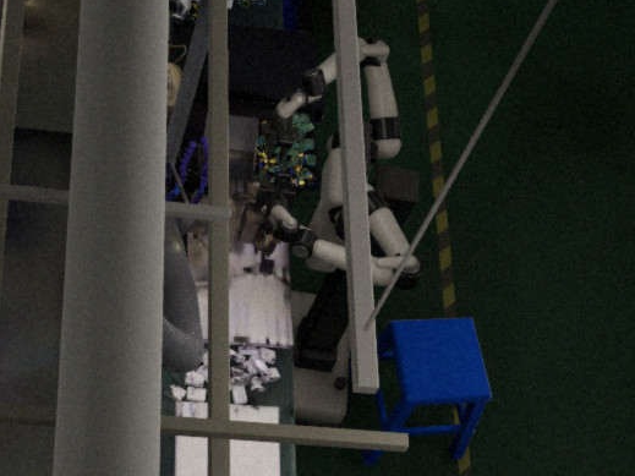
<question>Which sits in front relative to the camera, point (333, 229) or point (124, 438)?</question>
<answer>In this photo, of point (333, 229) and point (124, 438), the one closer to the camera is point (124, 438).</answer>
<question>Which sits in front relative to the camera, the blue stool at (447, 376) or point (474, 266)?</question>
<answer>In this photo, of the blue stool at (447, 376) and point (474, 266), the one closer to the camera is the blue stool at (447, 376).</answer>
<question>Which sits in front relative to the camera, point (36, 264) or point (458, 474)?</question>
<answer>In this photo, of point (36, 264) and point (458, 474), the one closer to the camera is point (36, 264).</answer>
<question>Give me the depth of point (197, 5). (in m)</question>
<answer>From the lens, point (197, 5) is about 5.17 metres away.</answer>
